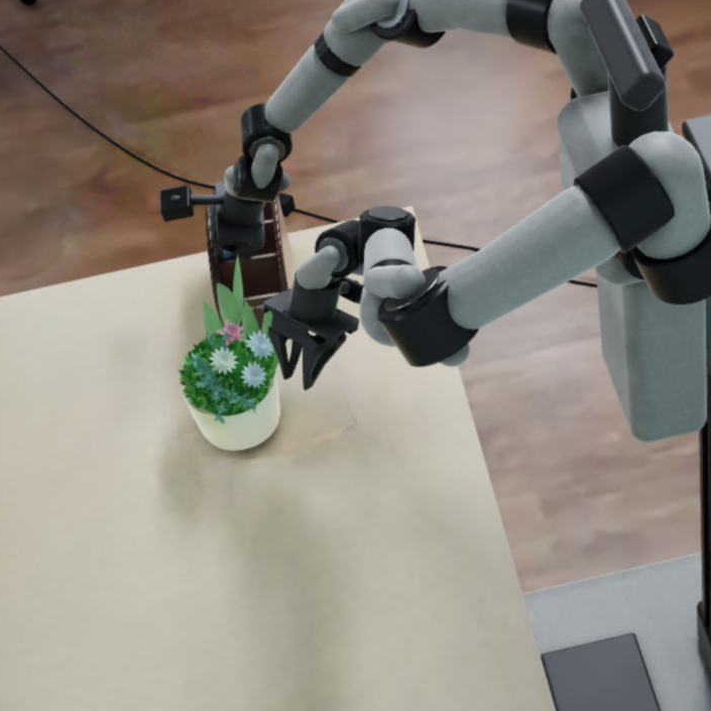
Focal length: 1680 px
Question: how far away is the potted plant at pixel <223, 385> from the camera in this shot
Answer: 2.14 meters

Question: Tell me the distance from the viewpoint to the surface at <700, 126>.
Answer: 1.81 meters

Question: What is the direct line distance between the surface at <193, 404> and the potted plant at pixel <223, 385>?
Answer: 0.07 meters

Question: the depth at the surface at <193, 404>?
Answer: 2.19 meters

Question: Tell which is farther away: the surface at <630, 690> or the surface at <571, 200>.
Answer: the surface at <630, 690>

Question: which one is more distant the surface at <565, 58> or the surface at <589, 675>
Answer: the surface at <589, 675>

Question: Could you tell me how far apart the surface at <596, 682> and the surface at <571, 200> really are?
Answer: 1.15 meters

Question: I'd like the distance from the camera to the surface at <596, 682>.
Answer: 2.54 meters

